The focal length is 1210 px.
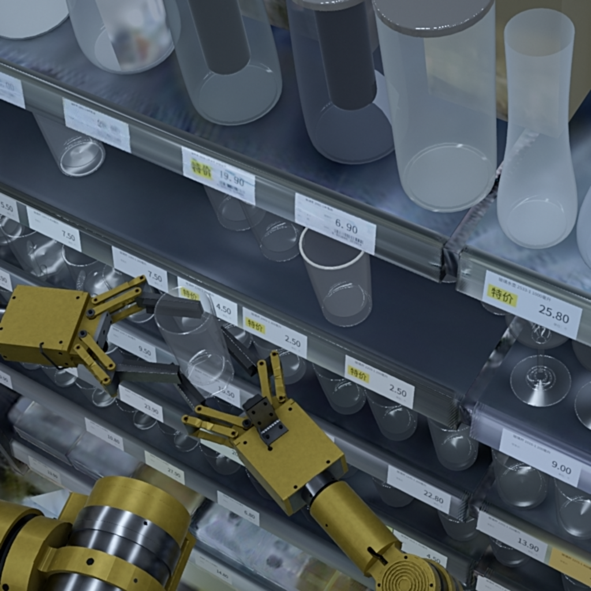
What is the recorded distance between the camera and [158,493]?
104.9cm

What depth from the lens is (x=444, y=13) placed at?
968mm

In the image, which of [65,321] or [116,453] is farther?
[116,453]

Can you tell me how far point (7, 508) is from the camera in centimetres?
105.5

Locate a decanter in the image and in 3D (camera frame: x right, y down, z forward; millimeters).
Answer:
(530, 47), at (192, -202, 987)

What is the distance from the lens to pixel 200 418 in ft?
4.424

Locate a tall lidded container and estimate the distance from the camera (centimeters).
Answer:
(452, 58), 98.8 centimeters

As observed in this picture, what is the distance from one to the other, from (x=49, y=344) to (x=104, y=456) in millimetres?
1277

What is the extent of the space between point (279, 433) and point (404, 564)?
7.86 inches

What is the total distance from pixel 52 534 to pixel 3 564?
1.87 inches

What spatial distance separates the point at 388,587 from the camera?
120.2 centimetres

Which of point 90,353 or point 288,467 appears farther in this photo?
point 90,353

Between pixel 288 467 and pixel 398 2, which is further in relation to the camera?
pixel 288 467

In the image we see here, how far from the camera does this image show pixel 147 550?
1025mm

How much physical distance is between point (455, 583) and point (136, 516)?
39.3cm

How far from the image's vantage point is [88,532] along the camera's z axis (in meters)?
1.028

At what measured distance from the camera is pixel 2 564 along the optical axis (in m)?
1.026

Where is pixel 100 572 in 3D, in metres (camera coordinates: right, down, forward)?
(-0.160, 0.228, 0.994)

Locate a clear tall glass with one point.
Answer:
(193, 307)

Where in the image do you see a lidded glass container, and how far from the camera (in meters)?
(243, 63), 1.197 meters

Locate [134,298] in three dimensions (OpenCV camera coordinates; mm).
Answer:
(-188, 3, 1414)

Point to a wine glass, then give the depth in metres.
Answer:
(543, 375), 1.363 metres
